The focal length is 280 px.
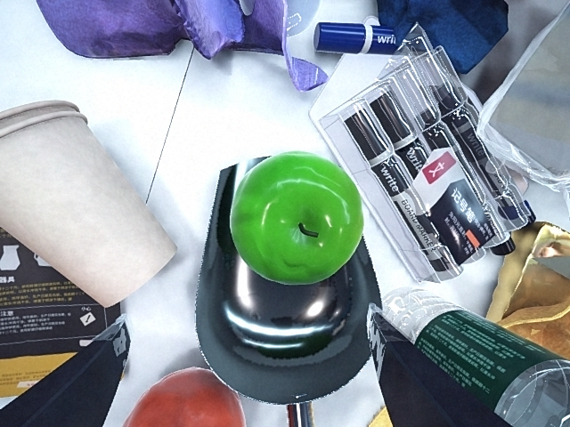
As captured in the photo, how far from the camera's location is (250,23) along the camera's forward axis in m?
0.199

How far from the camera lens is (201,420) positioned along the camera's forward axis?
0.159m

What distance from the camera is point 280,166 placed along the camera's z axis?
15.1 centimetres

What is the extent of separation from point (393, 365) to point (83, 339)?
0.691 feet

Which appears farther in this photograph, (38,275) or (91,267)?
(38,275)

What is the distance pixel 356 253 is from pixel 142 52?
208mm

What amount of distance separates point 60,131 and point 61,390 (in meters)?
0.121

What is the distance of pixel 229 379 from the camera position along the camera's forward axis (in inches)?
6.76

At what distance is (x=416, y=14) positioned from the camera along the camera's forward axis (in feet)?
0.641

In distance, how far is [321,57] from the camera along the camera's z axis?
21.8 centimetres

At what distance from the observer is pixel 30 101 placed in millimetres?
188

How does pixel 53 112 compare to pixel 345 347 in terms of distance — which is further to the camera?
pixel 345 347

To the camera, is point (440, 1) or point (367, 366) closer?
point (440, 1)

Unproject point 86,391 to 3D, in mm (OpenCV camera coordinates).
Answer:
(-57, 51, 80)

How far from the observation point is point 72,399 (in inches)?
2.97

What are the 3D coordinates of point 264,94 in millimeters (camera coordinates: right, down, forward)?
(-16, -90, 213)

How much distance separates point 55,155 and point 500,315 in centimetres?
32.8
